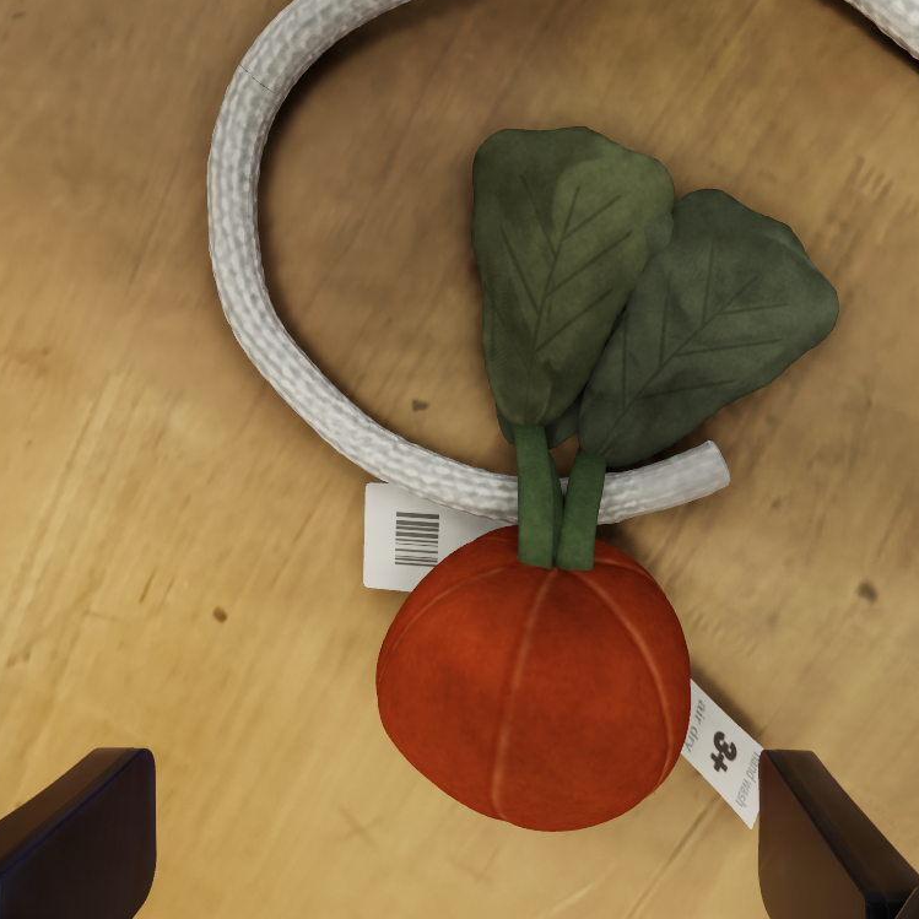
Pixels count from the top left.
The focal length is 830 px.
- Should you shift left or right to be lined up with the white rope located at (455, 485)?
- The answer is left.
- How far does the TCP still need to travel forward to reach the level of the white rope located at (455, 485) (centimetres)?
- I'd say 10.5 cm.
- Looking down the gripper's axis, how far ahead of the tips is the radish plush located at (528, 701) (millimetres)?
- The radish plush located at (528, 701): 53 mm.
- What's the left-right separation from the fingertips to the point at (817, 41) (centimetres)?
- Just about 8.5 cm to the right.
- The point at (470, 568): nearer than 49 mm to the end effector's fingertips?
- No.
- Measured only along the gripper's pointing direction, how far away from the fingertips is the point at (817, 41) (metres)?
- 0.097 m ahead.
